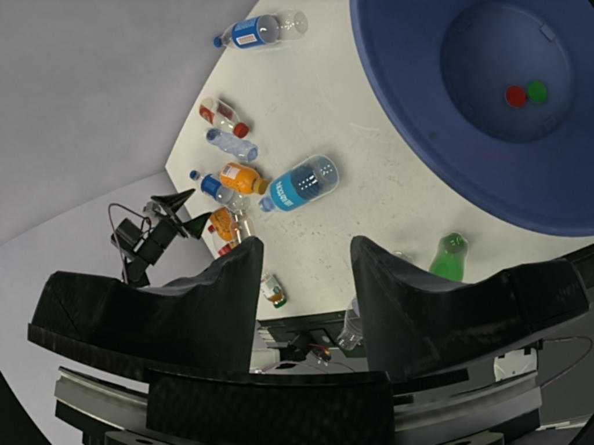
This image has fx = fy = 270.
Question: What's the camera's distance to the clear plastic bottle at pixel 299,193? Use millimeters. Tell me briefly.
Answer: Close to 485mm.

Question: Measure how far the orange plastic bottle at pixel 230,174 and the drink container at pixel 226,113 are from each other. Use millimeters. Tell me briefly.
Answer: Close to 142mm.

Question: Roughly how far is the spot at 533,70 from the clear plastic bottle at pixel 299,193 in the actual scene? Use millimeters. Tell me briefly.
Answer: ~439mm

